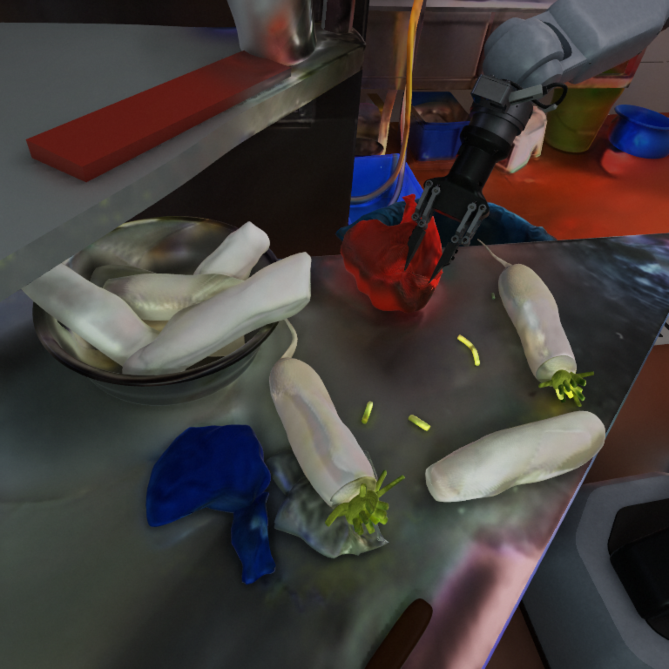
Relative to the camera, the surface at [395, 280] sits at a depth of 33.0 inches.
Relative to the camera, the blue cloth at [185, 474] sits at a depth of 25.5 inches.
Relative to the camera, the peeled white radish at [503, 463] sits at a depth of 26.0 inches.
